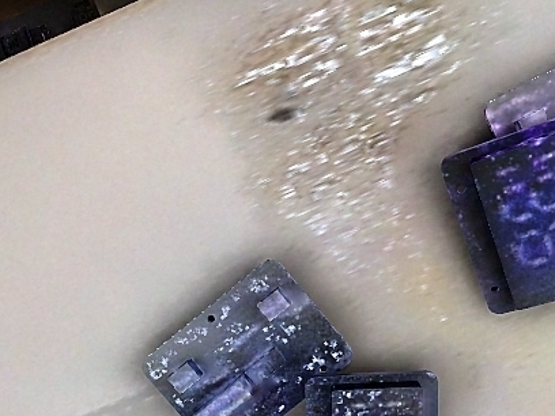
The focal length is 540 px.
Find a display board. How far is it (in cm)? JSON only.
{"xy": [221, 367], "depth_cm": 13.4}
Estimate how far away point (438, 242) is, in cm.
13.7
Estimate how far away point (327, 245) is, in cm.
13.7
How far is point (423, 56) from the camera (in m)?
0.133
